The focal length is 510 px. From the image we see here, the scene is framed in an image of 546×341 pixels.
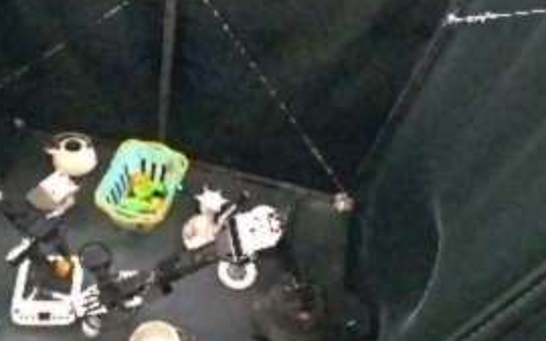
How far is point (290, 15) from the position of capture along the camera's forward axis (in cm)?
120.6

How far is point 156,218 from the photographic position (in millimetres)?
1304

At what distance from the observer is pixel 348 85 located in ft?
4.36

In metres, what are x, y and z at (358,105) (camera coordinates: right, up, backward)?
(0.220, 0.166, -1.372)

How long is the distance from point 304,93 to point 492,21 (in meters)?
0.52

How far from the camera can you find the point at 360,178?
153.8cm

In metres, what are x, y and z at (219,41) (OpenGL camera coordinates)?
(-0.135, 0.317, -1.279)

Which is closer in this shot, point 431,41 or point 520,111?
point 520,111

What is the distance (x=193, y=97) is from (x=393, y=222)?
63.0 centimetres

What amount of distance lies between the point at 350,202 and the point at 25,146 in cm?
101.3

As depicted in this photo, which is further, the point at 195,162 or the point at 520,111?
the point at 195,162

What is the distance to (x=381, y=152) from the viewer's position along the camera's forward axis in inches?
56.91

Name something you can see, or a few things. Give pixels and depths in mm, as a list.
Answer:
- toy kettle (79, 162): 1452 mm
- toy knife block (55, 186): 1298 mm
- toy utensil stand (215, 200): 1291 mm
- toy basket (128, 220): 1274 mm

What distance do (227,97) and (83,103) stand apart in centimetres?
44.2

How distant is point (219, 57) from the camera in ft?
4.31

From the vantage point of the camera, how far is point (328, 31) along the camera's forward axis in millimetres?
1224

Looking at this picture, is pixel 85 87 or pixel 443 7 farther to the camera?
pixel 85 87

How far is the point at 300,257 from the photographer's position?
1474mm
